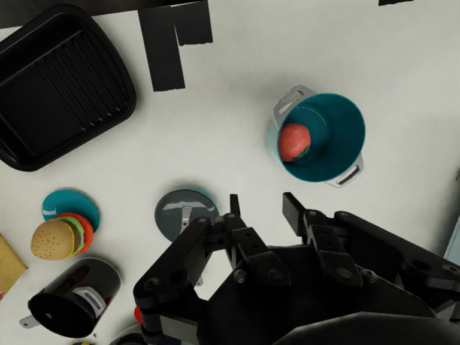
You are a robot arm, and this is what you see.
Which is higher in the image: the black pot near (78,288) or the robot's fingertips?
The robot's fingertips are higher in the image.

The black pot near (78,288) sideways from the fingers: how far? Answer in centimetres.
That's 27.7 cm to the left.

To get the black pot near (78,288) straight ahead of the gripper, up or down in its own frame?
Move the gripper down.

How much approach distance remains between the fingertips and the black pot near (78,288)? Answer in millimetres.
Roughly 81 mm ahead of the tips.

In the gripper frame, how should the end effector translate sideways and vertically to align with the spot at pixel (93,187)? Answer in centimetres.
The gripper should go 27.5 cm to the left and 4.2 cm down.

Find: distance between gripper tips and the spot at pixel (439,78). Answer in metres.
It's 0.371 m.

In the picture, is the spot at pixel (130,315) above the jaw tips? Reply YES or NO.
NO.

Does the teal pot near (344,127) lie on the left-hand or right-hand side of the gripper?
From what I can see, right.

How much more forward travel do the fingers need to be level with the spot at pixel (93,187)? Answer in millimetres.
The spot at pixel (93,187): 156 mm.

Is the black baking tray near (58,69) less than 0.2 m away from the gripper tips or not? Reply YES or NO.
NO

